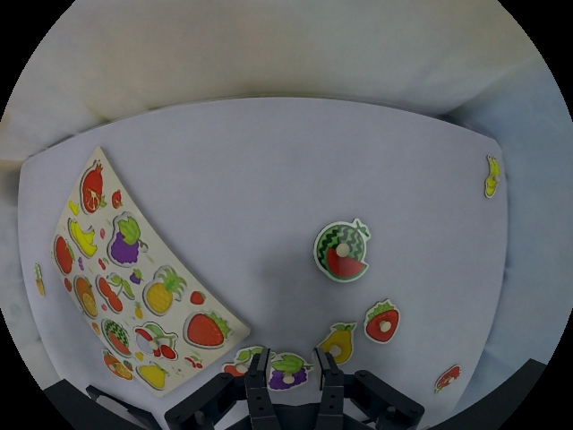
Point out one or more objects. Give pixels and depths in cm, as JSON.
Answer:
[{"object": "wooden fruit puzzle board", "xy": [124, 273], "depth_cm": 18.1}]

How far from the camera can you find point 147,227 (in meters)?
0.182

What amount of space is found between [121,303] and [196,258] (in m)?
0.133

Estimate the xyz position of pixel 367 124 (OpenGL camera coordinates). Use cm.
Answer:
(8.8, 9.7, -19.8)

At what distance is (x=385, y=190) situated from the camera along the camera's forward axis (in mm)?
199

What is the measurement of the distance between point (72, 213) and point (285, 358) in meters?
0.336

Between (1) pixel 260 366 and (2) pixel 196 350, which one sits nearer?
(1) pixel 260 366

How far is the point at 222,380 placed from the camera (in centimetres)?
9.8

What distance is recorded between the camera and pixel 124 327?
18.0cm

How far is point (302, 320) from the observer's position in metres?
0.195

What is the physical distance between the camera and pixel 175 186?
0.191 meters

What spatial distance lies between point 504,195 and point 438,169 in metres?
0.183

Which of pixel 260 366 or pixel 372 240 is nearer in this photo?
pixel 260 366

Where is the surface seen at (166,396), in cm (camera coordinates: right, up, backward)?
(-17.9, -27.1, -18.8)

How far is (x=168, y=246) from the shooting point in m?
0.185

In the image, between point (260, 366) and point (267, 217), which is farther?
point (267, 217)

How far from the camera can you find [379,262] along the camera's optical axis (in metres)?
0.198

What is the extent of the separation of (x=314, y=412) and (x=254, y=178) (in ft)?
0.619
